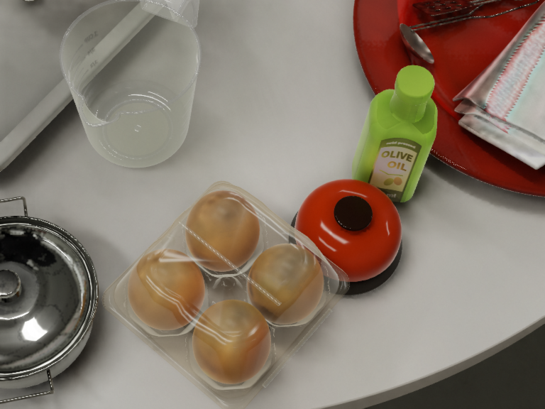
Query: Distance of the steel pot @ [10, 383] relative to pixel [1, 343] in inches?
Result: 1.2 inches.
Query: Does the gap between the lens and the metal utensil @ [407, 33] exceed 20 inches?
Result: Yep.
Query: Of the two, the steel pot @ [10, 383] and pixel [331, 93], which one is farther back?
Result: Pixel [331, 93].
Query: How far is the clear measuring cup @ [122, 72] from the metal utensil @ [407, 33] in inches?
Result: 7.8 inches.
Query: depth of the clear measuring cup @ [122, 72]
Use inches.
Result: 26.5 inches.
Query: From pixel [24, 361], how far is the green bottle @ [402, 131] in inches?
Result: 9.7 inches.
